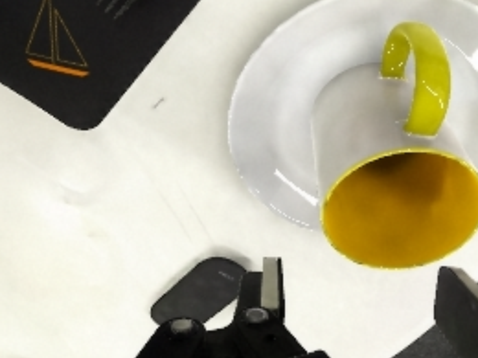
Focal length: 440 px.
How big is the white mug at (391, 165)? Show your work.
True span ~ 12.2 cm
Endpoints: (362, 64), (421, 265)
Span in pixels = sqrt((421 - 362)**2 + (265 - 64)**2) = 209 px
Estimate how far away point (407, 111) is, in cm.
22.4
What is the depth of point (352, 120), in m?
0.23
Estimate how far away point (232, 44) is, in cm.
27.7
